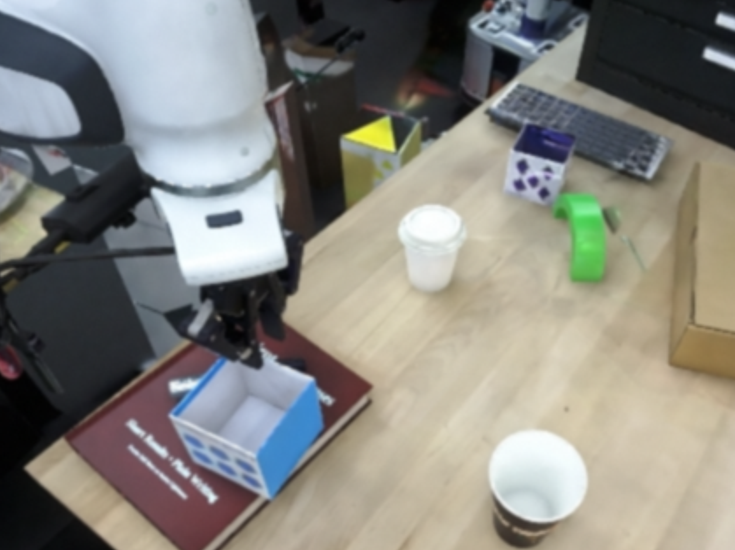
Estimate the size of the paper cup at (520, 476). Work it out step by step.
Physical size ≈ 8.5 cm
Edges: (494, 450), (562, 518)
Size in the image = √((562 - 494)² + (518 - 450)²) = 96 px
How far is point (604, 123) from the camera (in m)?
1.087
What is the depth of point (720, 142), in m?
1.110
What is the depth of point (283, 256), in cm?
41.0
